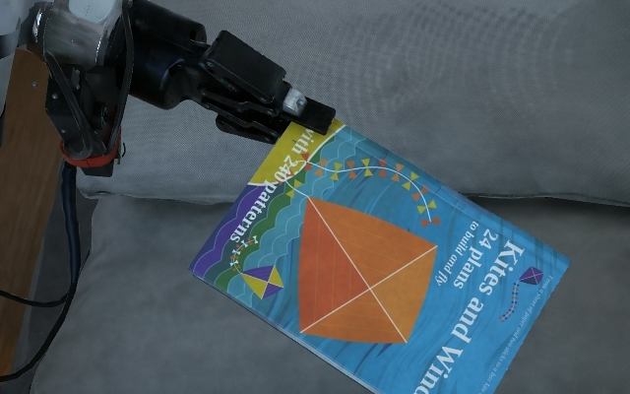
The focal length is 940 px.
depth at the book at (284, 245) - 691 millimeters
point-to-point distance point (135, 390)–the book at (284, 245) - 400 millimeters
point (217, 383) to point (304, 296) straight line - 358 millimeters
